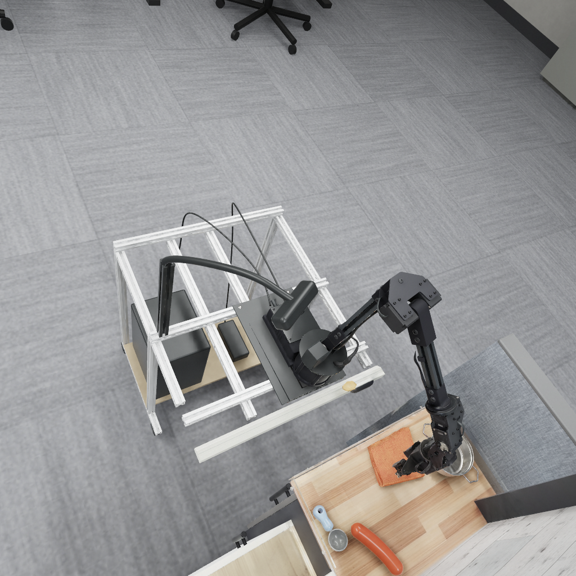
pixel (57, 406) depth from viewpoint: 1.40 metres
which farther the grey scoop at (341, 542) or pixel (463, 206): Pixel (463, 206)
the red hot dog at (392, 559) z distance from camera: 0.82 metres
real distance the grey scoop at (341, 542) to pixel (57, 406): 0.99 metres
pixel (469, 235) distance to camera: 2.36 metres
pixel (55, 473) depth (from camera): 1.30 metres
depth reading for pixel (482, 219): 2.46 metres
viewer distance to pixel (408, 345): 1.87 metres
